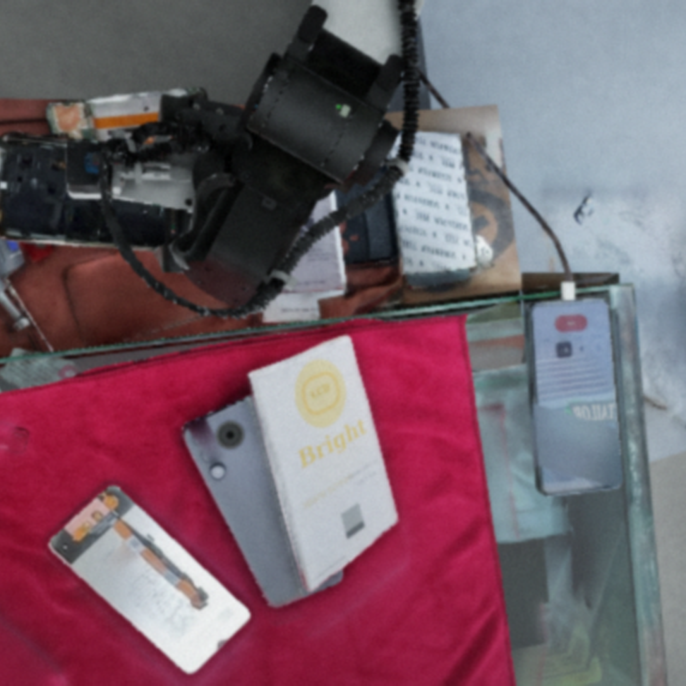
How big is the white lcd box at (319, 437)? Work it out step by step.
True size ≈ 17.9 cm
Edges: (298, 354), (352, 560)
Size in pixels = √((352 - 298)² + (560 - 354)²) = 213 px
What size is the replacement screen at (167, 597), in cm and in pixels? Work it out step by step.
True size ≈ 16.3 cm
Edges: (79, 513), (220, 647)
Size in pixels = √((220 - 79)² + (647 - 513)²) = 195 px
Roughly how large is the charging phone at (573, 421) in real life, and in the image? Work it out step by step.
True size ≈ 17.5 cm
Edges: (563, 300), (579, 491)
Size in pixels = √((579 - 563)² + (491 - 300)²) = 192 px
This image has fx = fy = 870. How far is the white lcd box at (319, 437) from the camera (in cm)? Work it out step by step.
Depth = focal length · true size / size in pixels = 870 · 17.9 / 213 = 73.1 cm
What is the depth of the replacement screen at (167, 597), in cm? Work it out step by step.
Depth = focal length · true size / size in pixels = 870 · 16.3 / 195 = 72.7 cm
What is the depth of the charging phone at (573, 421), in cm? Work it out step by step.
Depth = focal length · true size / size in pixels = 870 · 17.5 / 192 = 79.3 cm
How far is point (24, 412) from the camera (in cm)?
69.6
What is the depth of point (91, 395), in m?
0.71
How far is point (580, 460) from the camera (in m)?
0.79
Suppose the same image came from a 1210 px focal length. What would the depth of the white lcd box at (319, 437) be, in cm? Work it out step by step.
Depth = focal length · true size / size in pixels = 1210 · 17.9 / 213 = 101.7 cm
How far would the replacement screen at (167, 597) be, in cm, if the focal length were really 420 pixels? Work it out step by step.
Depth = focal length · true size / size in pixels = 420 · 16.3 / 195 = 35.1 cm
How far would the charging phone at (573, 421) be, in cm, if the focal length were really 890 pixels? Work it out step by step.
Depth = focal length · true size / size in pixels = 890 · 17.5 / 192 = 81.1 cm
